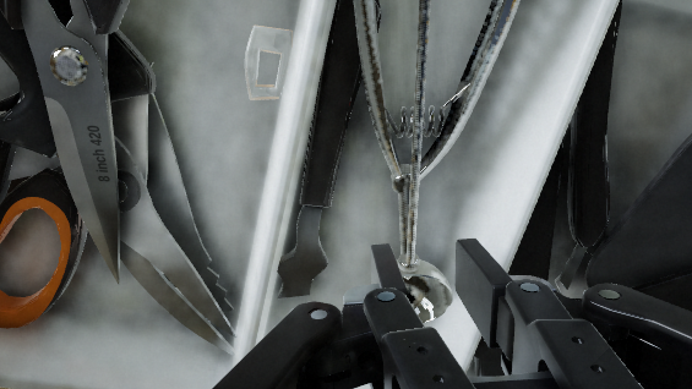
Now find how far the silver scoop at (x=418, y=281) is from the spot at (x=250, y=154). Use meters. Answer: I'd say 0.11 meters.
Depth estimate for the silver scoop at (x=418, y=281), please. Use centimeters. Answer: I'd say 24 centimeters.
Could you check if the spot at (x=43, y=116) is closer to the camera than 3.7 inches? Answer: No
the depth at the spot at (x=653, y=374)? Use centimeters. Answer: The spot at (x=653, y=374) sits about 12 centimeters away.
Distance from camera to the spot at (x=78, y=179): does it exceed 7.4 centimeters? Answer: Yes
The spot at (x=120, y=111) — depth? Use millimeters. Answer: The camera is 179 millimeters from the spot at (x=120, y=111).
